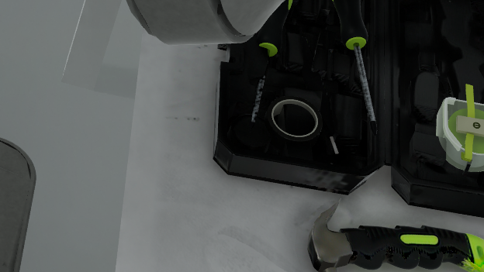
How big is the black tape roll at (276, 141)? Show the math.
True span: about 5.2 cm
Edge pixels: (265, 124), (322, 120)
Apparent span = sqrt((322 - 265)^2 + (124 - 120)^2) = 57 px
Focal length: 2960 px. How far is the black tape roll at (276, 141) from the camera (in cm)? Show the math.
Depth = focal length * true span / apparent span = 2960 * 5.2 / 57 = 270.0 cm
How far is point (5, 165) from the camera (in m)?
3.145
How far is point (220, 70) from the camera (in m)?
2.622
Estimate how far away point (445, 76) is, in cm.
272.6
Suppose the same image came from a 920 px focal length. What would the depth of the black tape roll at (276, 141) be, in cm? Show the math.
Depth = focal length * true span / apparent span = 920 * 5.2 / 57 = 83.9 cm
